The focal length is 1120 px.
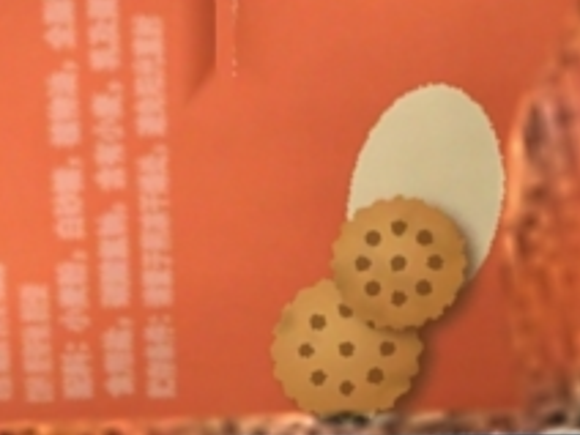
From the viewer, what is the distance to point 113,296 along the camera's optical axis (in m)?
0.127

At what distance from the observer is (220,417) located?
130 millimetres

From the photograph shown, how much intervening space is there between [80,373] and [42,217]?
0.018m

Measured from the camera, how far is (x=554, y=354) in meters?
0.131

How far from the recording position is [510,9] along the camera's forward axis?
0.411 feet

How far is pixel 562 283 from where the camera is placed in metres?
0.129

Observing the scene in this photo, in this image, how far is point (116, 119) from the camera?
124mm

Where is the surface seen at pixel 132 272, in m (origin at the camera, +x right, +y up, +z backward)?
(-0.018, -0.006, -0.126)

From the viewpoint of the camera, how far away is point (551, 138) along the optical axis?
0.416 ft

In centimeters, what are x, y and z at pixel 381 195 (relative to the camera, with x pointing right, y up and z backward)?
(1.0, 0.2, -12.7)

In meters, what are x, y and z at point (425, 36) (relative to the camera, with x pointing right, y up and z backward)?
(0.015, 0.020, -0.125)

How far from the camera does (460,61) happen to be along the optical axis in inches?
4.94

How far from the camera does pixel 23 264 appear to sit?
0.412ft
